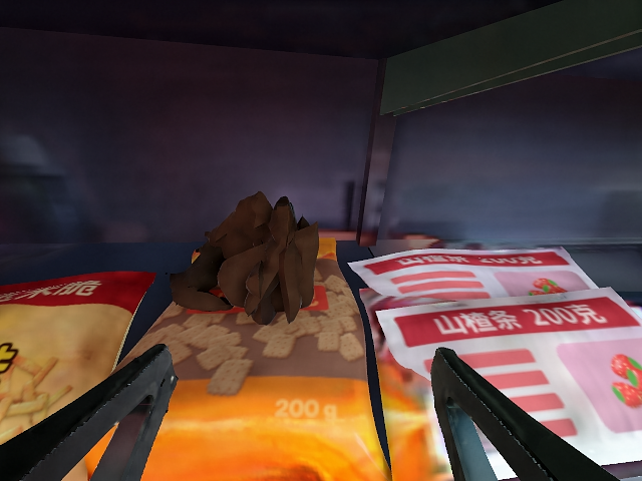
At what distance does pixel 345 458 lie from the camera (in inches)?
6.40

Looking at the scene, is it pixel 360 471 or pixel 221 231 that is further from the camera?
pixel 221 231

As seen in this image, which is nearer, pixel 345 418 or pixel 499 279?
pixel 345 418

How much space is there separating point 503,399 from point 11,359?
0.27m

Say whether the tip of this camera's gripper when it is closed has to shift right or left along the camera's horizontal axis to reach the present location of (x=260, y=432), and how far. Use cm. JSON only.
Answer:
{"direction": "left", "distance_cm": 3.1}

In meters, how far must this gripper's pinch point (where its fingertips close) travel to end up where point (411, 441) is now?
0.12

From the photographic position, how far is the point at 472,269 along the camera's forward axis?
30.1 cm

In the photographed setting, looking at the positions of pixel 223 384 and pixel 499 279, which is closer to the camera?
pixel 223 384

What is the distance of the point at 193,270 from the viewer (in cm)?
27.1

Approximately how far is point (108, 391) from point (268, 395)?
0.13 meters

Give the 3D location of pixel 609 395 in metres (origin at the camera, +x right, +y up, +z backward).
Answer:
(0.204, -0.110, -0.200)

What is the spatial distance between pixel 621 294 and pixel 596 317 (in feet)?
0.49

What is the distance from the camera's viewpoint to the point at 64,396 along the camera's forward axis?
0.17m

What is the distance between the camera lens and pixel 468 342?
0.22 meters

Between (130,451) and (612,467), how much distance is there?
0.901ft

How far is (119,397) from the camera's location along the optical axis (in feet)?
0.23

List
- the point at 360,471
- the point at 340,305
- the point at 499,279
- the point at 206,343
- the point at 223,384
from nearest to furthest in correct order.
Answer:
the point at 360,471
the point at 223,384
the point at 206,343
the point at 340,305
the point at 499,279

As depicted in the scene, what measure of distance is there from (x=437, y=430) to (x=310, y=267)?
130 mm

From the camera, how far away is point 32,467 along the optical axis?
0.05 m

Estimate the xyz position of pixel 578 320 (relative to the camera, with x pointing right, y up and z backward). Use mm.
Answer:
(220, -68, -243)

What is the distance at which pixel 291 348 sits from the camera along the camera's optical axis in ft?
0.71

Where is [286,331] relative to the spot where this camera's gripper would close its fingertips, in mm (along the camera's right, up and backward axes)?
(-23, -35, -138)

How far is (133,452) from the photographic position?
7.6cm

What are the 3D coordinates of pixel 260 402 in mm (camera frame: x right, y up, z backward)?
(-38, -102, -178)

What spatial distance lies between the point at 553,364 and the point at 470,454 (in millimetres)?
192

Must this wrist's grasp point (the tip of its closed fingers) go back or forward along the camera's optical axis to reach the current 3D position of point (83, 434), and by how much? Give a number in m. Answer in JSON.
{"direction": "back", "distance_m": 0.036}

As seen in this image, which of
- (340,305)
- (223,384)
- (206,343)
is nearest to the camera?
(223,384)
